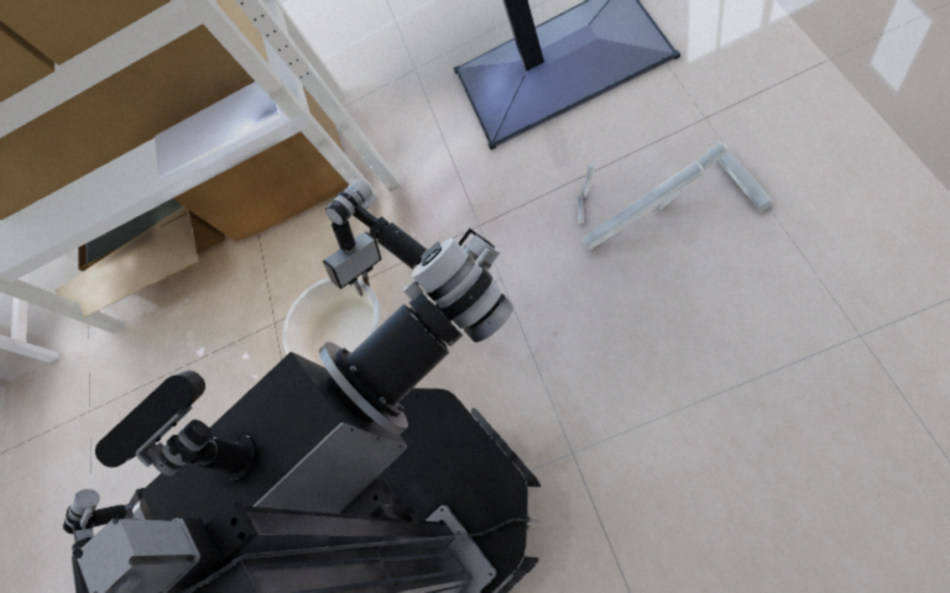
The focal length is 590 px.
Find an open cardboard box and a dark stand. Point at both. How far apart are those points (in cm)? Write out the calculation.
Open cardboard box: pixel (129, 273), depth ≈ 211.7 cm
Dark stand: pixel (541, 89), depth ≈ 205.0 cm
Offset across the image ≈ 161.4 cm
Depth offset = 211.7 - 205.0 = 6.7 cm
Total distance = √(offset across the image² + depth offset²) = √(161.4² + 6.7²) = 161.5 cm
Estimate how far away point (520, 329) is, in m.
1.79
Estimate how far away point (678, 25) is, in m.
2.03
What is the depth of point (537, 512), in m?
1.58
